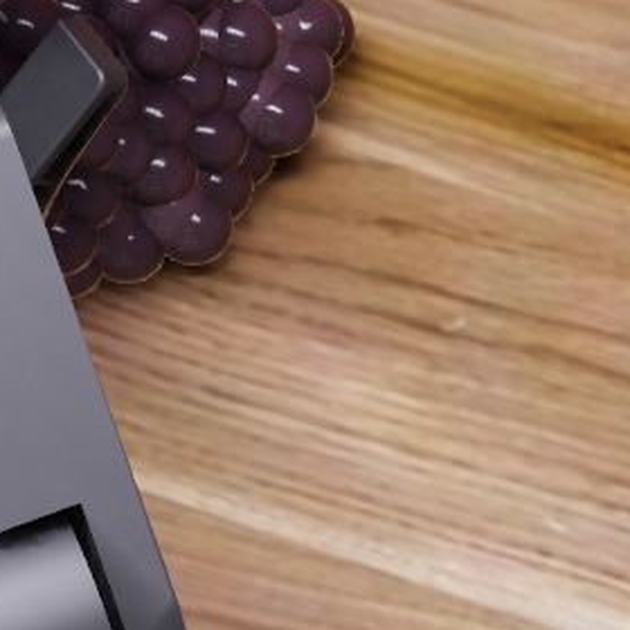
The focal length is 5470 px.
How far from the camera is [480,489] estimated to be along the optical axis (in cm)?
132.1

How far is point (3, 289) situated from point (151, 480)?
0.43 meters

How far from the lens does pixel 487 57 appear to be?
1.38m

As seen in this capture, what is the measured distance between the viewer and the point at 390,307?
4.408 feet

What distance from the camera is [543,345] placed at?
4.395ft

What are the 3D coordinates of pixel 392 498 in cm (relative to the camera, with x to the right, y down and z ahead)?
(1.9, 4.4, 131.9)

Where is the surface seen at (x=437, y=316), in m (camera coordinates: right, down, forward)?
(0.030, 0.000, 1.343)

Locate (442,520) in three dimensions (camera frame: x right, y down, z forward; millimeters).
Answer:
(31, 49, 1317)

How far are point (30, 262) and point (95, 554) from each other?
0.162 feet

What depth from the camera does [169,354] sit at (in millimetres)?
1336

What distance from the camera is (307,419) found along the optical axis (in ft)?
4.36

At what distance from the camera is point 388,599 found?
1.31 metres

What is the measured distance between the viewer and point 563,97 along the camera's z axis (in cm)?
137.3

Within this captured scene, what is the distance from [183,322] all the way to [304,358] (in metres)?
0.03

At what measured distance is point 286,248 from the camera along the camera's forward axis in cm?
135.1

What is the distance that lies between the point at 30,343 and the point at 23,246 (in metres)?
0.02
